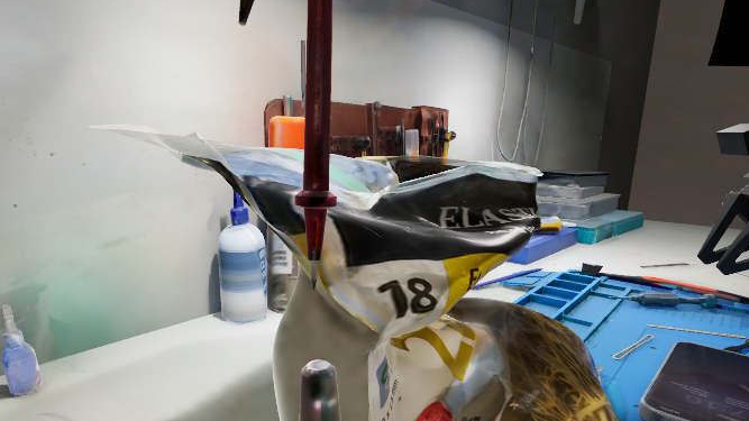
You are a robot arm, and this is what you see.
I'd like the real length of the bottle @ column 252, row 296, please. 0.10 m end to end.
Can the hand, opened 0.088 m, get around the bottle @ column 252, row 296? Yes
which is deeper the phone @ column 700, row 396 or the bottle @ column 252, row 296 The bottle sits farther back.
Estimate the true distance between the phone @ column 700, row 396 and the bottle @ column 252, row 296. ~0.37 m
